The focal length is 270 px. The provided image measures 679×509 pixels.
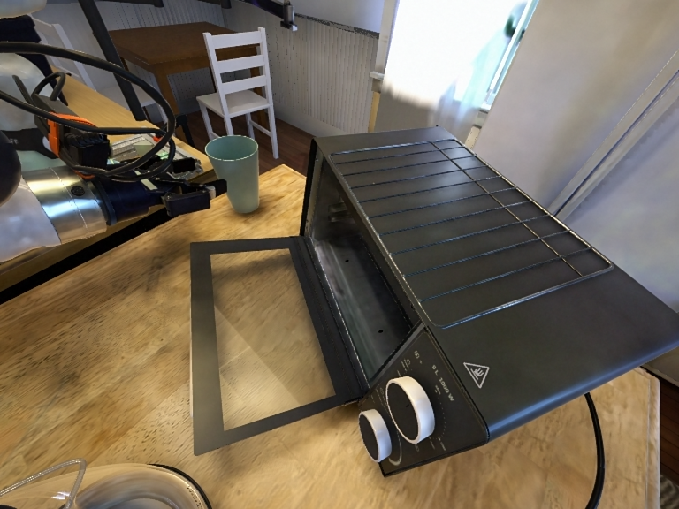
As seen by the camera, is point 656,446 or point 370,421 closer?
point 370,421

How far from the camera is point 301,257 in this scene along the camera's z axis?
0.451 m

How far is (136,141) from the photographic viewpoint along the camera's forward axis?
75.7cm

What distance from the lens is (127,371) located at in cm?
34.8

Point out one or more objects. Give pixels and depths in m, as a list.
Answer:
- black toaster oven (250, 345): 0.334 m
- wire rack (517, 189): 0.309 m
- teal plastic cup (226, 161): 0.451 m

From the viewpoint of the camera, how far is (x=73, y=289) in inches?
16.45

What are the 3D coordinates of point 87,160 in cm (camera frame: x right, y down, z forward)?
(-26.6, -9.9, 28.7)

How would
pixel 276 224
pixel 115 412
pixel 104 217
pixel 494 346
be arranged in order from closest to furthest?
1. pixel 494 346
2. pixel 115 412
3. pixel 104 217
4. pixel 276 224

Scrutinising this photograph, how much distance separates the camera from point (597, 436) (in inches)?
11.39

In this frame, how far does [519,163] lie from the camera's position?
1.035 meters

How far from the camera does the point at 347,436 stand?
0.319 metres

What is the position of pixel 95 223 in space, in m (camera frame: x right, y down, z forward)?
(-0.303, -0.039, 0.338)

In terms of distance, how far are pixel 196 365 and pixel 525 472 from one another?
39.0 cm

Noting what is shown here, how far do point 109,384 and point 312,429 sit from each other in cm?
25.8

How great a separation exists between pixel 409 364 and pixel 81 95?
144.7cm

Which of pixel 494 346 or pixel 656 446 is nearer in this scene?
pixel 494 346

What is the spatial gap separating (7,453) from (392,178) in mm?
507

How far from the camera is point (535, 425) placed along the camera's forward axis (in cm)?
34.1
